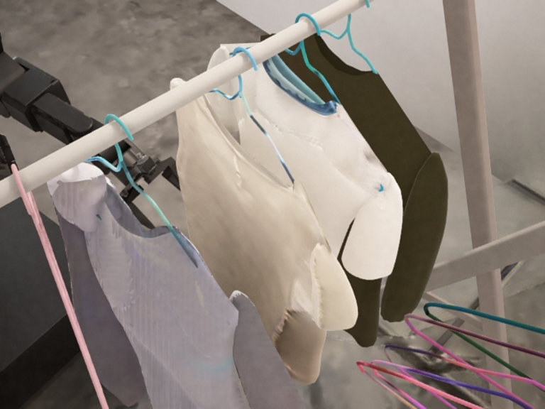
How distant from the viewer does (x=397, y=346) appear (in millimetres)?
682

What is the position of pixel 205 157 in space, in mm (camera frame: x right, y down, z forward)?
(-100, -70, 909)

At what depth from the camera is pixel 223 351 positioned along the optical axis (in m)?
0.704

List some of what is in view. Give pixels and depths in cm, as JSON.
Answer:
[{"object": "metal clothes rack", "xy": [467, 73], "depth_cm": 97.5}, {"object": "pink clothes hanger", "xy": [63, 295], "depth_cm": 59.4}, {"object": "wire hanger", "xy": [426, 311], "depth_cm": 70.1}]

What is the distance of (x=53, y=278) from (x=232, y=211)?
100.6 cm

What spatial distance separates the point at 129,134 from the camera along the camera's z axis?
608mm

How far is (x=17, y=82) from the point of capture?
1.278 m

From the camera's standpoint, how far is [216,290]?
669mm

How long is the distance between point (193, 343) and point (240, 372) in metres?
0.070

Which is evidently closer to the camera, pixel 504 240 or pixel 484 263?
pixel 504 240

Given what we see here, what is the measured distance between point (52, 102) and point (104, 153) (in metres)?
0.175

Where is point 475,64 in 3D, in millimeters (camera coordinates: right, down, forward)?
(321, -221, 964)

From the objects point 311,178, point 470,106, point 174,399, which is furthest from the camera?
point 470,106

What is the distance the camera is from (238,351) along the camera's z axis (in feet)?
2.290

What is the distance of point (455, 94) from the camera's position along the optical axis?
101.4cm

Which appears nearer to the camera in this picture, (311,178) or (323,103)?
(323,103)

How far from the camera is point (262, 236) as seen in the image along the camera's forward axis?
87.7 cm

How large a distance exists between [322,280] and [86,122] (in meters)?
0.679
